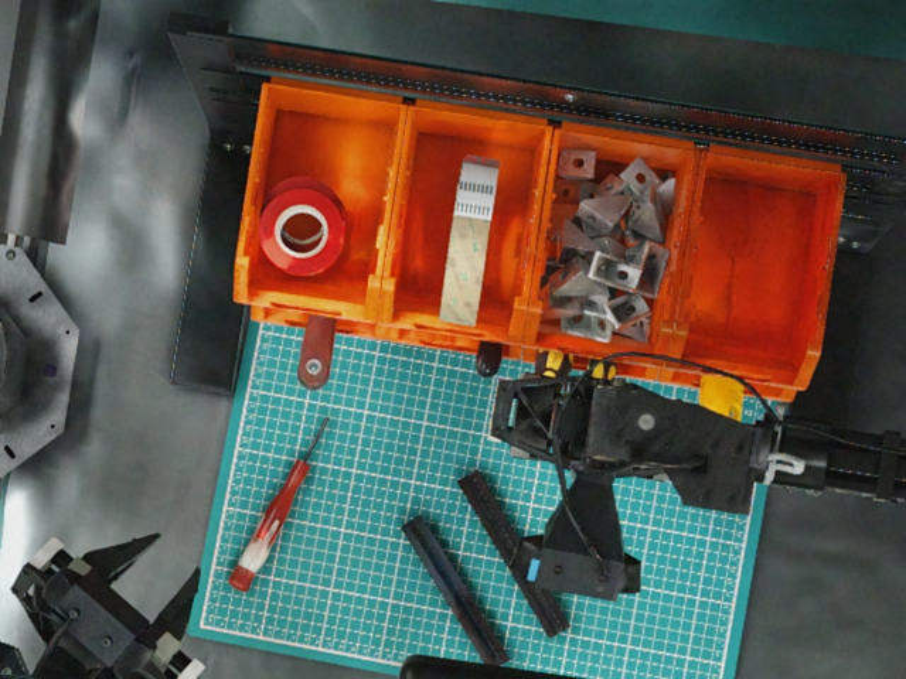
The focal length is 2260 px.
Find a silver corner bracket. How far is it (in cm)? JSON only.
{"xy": [639, 191], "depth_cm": 165.2}
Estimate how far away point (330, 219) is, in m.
1.601
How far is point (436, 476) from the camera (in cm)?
188.1
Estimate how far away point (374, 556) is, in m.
1.873
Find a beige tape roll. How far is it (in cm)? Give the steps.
Location: (469, 285)
Endpoints: (456, 323), (481, 157)
Size in the image = sqrt((481 - 456)^2 + (323 - 157)^2) = 168 px
Real size: about 11.9 cm
Distance from the camera = focal length * real size / size in the image = 2260 * 11.9 / 168 = 160.1 cm
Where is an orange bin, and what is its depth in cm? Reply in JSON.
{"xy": [743, 244], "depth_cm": 168.0}
